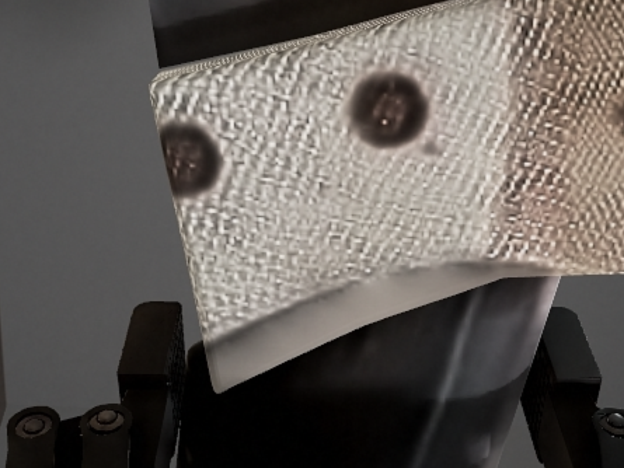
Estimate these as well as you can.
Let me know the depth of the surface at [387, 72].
Close to 13.2 cm.
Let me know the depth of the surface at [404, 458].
Close to 14.7 cm.
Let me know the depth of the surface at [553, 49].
Close to 13.3 cm.
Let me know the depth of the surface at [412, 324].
Close to 14.2 cm.
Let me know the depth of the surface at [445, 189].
Close to 13.7 cm.
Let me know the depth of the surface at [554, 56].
Close to 13.3 cm.
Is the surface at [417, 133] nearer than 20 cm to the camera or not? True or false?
True
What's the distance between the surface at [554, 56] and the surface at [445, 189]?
2.4 cm
